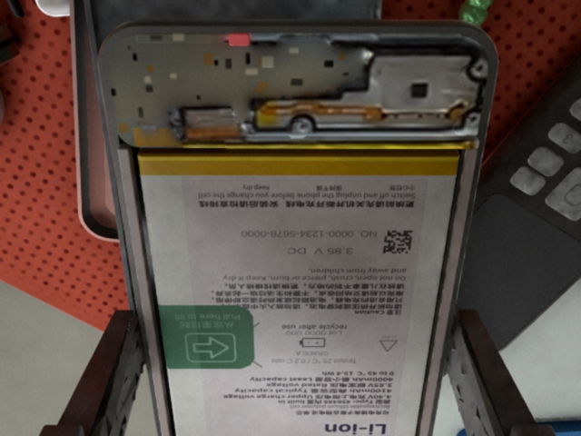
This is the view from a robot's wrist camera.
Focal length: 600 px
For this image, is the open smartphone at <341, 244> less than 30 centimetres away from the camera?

yes

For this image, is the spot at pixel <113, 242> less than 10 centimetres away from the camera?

no

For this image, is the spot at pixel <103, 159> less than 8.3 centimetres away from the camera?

no

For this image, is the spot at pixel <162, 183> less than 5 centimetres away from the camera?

no

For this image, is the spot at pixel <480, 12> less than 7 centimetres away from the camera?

no

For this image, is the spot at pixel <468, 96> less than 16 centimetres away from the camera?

yes

